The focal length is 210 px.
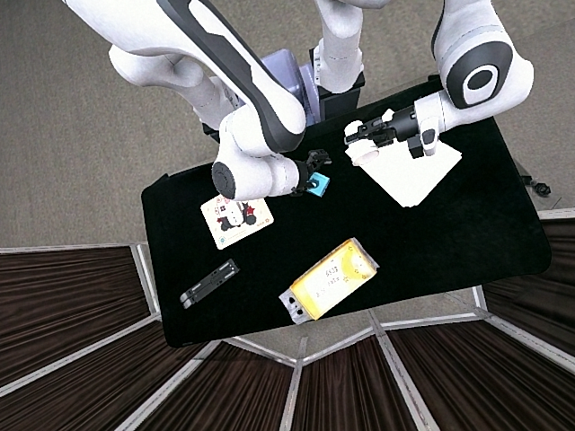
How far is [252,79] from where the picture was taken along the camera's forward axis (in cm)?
28.9

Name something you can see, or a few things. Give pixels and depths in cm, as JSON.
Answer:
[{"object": "black folded laptop stand", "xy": [227, 269], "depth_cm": 81.2}, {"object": "white mouse", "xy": [234, 207], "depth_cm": 80.8}, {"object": "yellow tissue pack", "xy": [317, 299], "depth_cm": 67.0}, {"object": "white paper cup", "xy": [361, 145], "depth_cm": 54.1}, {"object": "cartoon mousepad", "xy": [225, 238], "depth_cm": 83.7}]

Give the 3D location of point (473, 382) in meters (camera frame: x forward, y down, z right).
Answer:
(0.679, 0.549, 0.611)

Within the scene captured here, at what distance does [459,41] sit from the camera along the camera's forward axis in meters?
0.358

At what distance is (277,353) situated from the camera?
1.231m

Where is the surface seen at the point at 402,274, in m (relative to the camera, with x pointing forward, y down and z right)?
(0.705, 0.201, 0.392)

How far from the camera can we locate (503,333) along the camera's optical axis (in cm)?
86.6

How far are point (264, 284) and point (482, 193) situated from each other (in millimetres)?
812

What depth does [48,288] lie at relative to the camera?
93.5 cm

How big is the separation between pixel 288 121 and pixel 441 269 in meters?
0.705

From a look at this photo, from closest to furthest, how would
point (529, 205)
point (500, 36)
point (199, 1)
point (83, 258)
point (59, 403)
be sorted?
point (199, 1)
point (500, 36)
point (529, 205)
point (59, 403)
point (83, 258)

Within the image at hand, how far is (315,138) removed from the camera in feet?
2.638

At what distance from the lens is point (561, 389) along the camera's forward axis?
0.591 meters

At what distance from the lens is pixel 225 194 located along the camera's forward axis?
0.384 metres

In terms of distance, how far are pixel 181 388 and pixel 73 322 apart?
23.94 inches

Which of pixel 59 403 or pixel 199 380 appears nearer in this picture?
pixel 59 403

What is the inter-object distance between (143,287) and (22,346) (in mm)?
575

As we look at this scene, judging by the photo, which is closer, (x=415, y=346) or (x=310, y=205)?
(x=310, y=205)
